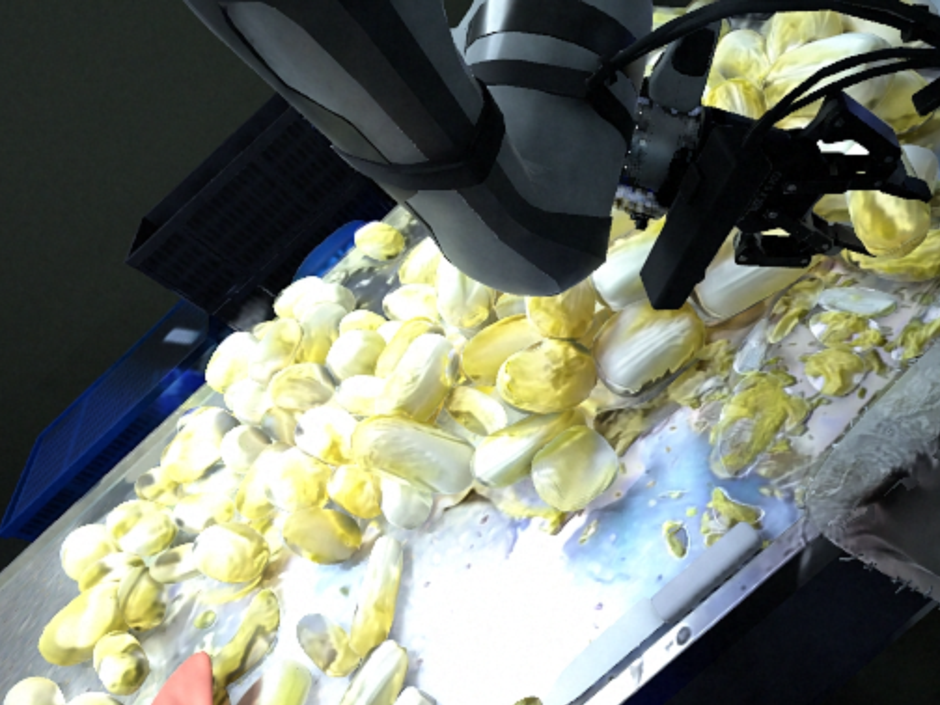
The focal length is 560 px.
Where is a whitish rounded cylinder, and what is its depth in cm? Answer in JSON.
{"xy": [894, 237], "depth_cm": 39.7}
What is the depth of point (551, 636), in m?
0.522
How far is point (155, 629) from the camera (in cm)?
87.5
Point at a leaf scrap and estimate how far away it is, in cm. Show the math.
Position in the image: (806, 291)
Edges: (766, 333), (820, 279)
Apparent span = sqrt((820 - 766)**2 + (333 - 279)**2) = 76 px
Physical span ~ 7.7 cm
Depth = focal length * physical span / apparent span = 560 * 7.7 / 76 = 56.7 cm
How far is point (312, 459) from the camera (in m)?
0.798
